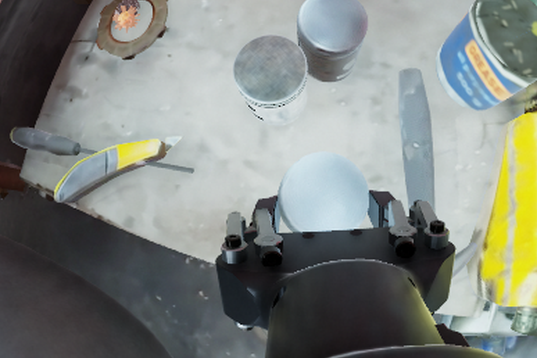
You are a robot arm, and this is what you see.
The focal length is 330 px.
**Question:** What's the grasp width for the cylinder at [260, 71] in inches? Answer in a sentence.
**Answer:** The physical width of the cylinder at [260, 71] comes out to 2.1 inches.

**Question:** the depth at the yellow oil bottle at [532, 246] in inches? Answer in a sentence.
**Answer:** The camera's distance to the yellow oil bottle at [532, 246] comes out to 9.6 inches.

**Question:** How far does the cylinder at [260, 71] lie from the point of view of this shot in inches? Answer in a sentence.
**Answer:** Measured from the camera, the cylinder at [260, 71] is 9.4 inches away.

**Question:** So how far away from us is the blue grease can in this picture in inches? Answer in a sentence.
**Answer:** Seen from the camera, the blue grease can lies at a depth of 9.1 inches.

